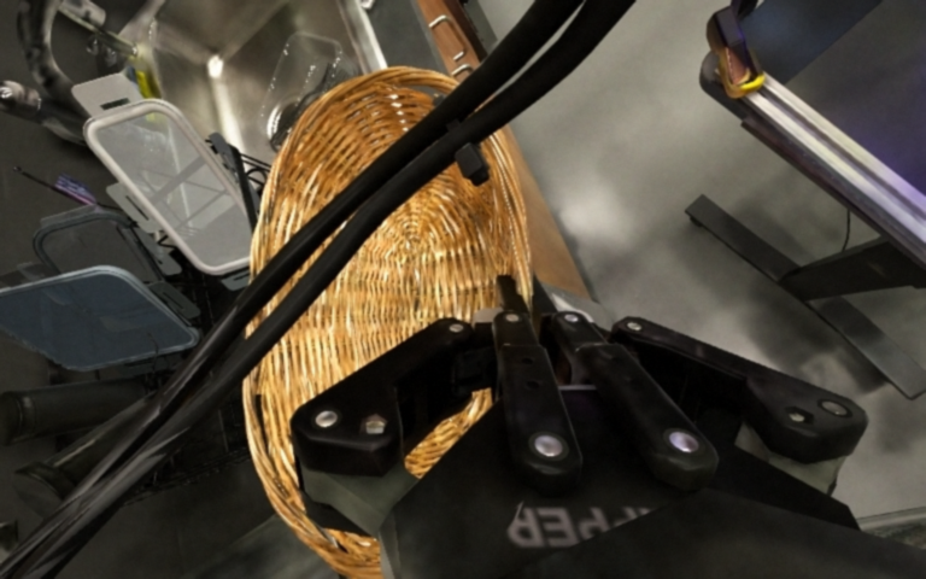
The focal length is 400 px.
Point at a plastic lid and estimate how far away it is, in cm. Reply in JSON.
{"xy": [207, 212], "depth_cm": 43.0}
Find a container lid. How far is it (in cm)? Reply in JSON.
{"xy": [24, 310], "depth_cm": 44.8}
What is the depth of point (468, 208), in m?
0.22
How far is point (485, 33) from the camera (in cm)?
127.9
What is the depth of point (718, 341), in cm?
105.5
